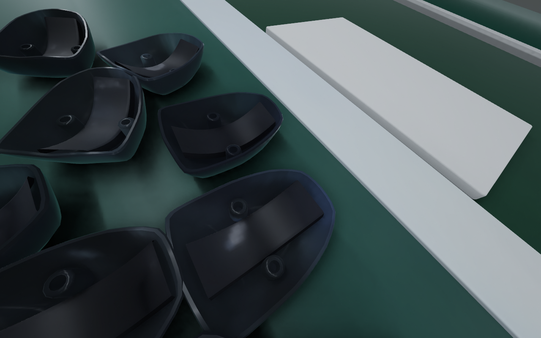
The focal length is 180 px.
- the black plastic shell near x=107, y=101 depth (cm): 7
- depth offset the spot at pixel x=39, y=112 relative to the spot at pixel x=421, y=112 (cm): -5
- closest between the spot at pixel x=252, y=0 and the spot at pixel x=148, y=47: spot at pixel x=148, y=47
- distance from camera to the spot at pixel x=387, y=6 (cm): 27
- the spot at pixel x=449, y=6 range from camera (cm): 31
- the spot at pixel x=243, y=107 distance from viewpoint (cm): 8
